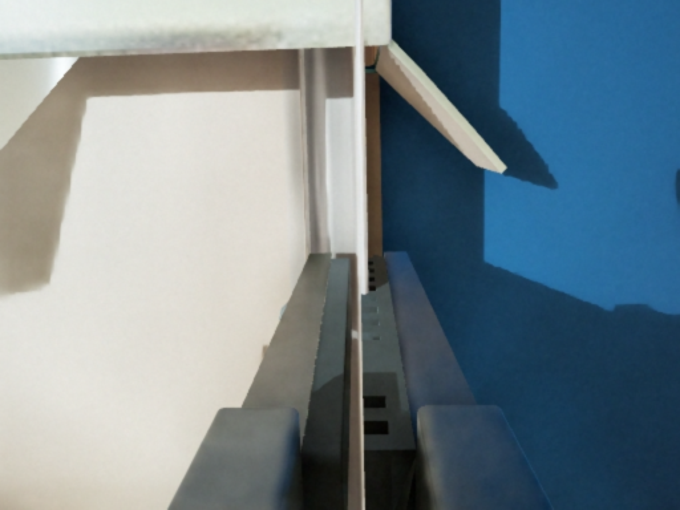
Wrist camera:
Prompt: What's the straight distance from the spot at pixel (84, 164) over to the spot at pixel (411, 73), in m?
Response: 0.054

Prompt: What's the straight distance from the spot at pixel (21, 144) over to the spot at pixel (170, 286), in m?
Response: 0.032

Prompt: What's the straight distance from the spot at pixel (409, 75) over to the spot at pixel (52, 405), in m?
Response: 0.081

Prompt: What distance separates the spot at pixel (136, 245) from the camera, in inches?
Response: 3.9

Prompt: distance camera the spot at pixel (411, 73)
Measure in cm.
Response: 7.7

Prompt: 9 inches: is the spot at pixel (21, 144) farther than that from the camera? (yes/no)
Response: no

